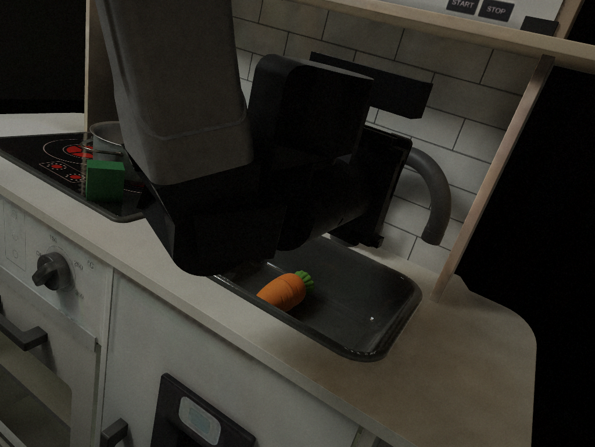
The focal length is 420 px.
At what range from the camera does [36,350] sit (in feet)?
1.744

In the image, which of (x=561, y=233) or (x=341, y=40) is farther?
(x=561, y=233)

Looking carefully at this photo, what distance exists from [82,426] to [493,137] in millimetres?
590

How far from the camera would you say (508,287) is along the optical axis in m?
1.188

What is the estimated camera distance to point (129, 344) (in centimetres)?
42.5

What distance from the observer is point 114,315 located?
42.6cm

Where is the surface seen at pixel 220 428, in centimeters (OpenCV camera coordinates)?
(-6.8, 18.2, 37.5)

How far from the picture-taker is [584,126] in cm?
103.0

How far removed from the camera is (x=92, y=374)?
478 millimetres

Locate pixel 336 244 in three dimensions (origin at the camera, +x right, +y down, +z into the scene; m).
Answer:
(0.047, 0.025, 0.515)

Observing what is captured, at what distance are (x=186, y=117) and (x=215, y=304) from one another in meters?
0.201

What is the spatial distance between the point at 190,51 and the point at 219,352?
0.839 ft

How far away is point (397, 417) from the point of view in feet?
0.962

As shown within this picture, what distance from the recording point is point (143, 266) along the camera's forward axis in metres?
0.384

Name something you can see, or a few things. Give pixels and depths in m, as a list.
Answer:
- tap spout [444, 206]: 0.428 m
- green block [110, 183]: 0.467 m
- oven knob [53, 278]: 0.443 m

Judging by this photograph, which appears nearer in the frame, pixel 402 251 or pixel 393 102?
pixel 393 102

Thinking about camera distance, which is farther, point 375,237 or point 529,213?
point 529,213

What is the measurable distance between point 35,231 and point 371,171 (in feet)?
1.226
